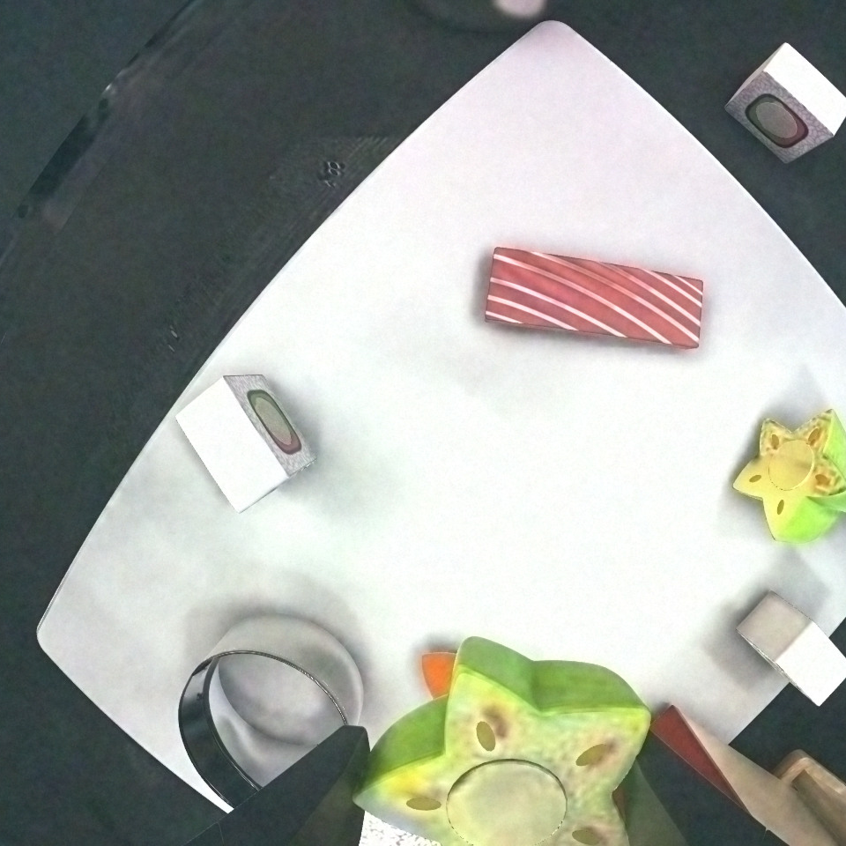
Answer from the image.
Sideways move to line up with the red striped flat block at pixel (658, 297), please. Answer in inches. Answer in a sentence. Answer: The horizontal offset in the image from the tool tip to the red striped flat block at pixel (658, 297) is 2.2 inches to the right.
From the camera, how far is the red striped flat block at pixel (658, 297) (inches)? Answer in a sentence. Answer: The red striped flat block at pixel (658, 297) is at a depth of 7.4 inches.
Side of the white block at pixel (246, 462) with respect to the end effector: left or right? Answer in a sentence. Answer: The lateral correction needed for the white block at pixel (246, 462) is to the left.
How far forward along the tool axis does the white block at pixel (246, 462) sit relative to the gripper's fingertips (inches)? Answer in a sentence. Answer: Ignoring sideways offset, the white block at pixel (246, 462) is ahead of the fingertips along the tool axis by 2.9 inches.
